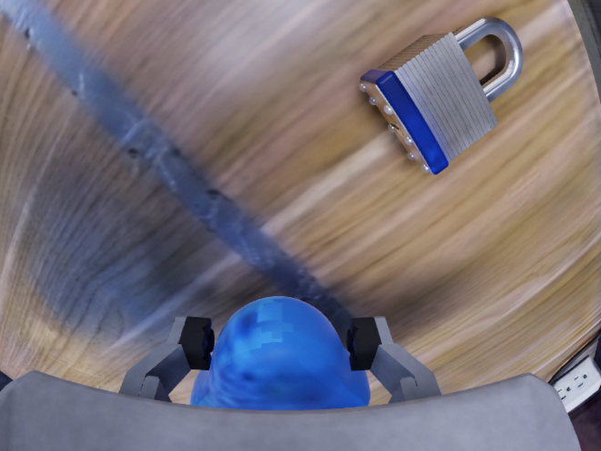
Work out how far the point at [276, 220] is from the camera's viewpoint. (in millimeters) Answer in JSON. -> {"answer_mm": 146}
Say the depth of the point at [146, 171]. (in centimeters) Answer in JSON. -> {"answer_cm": 13.0}
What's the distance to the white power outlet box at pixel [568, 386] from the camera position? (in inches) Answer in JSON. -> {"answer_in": 10.7}
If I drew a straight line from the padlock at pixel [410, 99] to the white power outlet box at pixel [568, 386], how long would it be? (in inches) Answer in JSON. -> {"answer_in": 18.2}
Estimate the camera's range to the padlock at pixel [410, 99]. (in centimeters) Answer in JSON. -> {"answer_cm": 9.6}
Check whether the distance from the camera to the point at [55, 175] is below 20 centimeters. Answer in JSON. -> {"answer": true}
